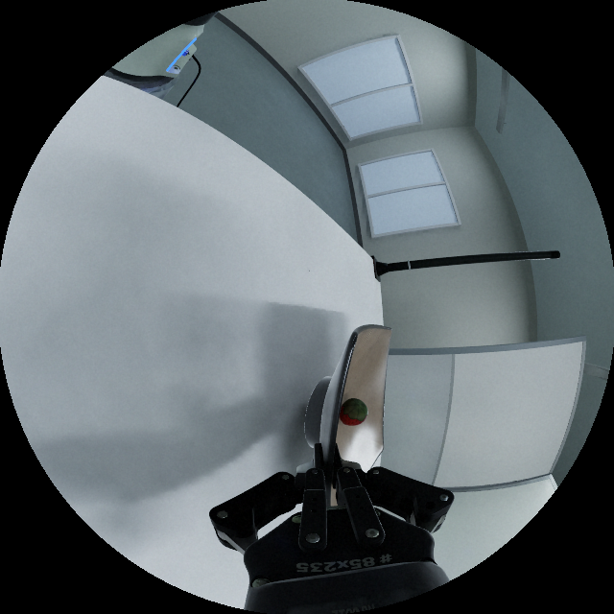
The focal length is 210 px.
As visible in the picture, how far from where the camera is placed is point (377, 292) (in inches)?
25.19

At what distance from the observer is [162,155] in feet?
0.327

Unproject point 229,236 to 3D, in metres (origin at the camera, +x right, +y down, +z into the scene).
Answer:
(-0.063, -0.057, 0.160)

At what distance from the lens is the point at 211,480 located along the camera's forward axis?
0.368 ft

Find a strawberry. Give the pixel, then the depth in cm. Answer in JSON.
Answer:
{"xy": [352, 407], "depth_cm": 20.8}

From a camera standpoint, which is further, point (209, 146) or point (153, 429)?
point (209, 146)

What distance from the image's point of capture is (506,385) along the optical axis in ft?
2.377

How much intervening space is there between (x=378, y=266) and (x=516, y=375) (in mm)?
1014

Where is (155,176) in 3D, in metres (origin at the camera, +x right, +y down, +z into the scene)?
(-0.102, -0.088, 0.099)

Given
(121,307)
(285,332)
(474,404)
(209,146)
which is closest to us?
(121,307)

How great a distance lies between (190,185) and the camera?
0.124 meters

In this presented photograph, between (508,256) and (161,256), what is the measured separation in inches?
31.10

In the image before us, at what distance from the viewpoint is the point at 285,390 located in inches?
8.09

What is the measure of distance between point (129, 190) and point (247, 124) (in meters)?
1.813

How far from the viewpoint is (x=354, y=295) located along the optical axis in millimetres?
425

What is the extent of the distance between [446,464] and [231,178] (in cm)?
157.2

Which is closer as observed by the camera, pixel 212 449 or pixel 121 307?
pixel 121 307

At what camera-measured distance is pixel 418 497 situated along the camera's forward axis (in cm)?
6.9
